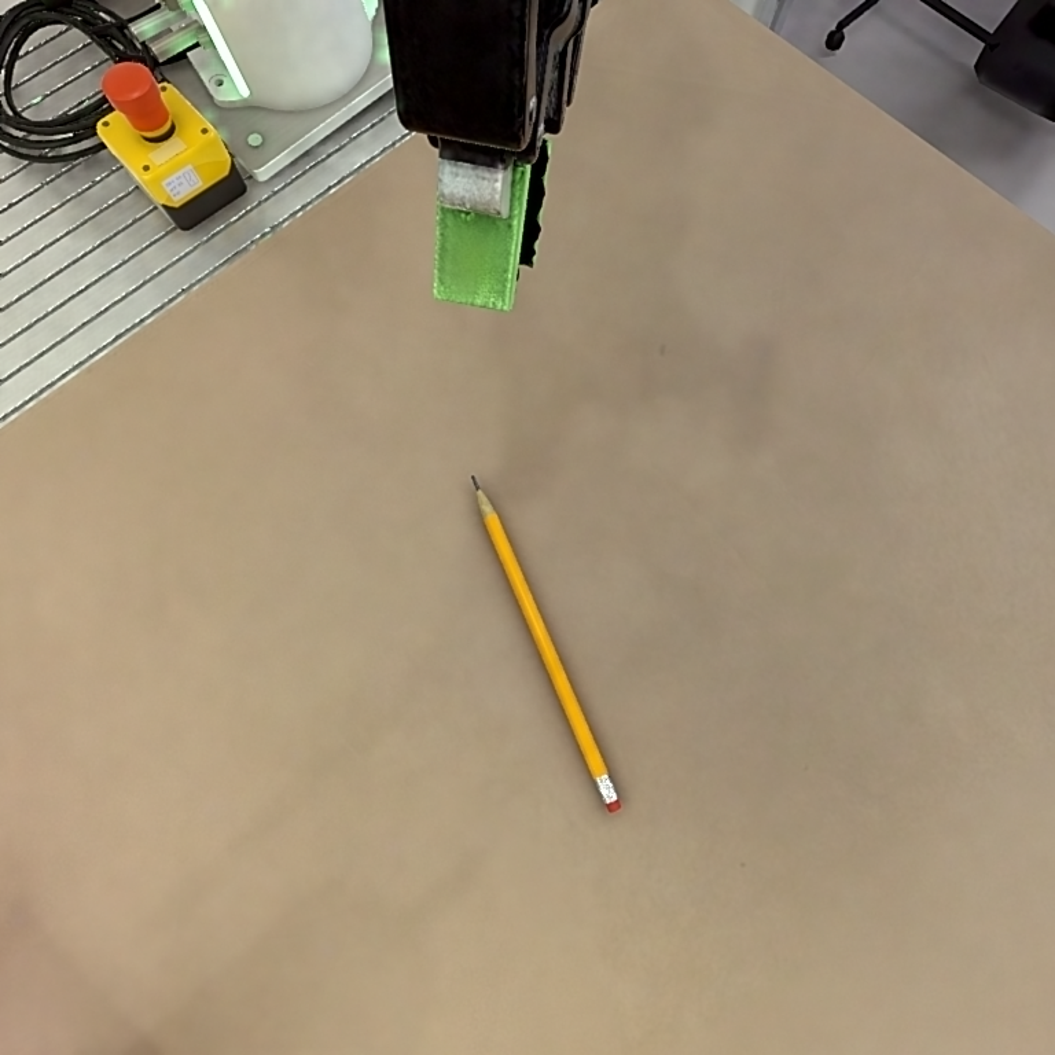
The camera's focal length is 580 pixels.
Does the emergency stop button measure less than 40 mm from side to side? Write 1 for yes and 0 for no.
0
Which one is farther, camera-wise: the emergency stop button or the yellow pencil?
The emergency stop button
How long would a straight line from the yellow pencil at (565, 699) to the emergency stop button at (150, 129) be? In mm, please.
About 539 mm
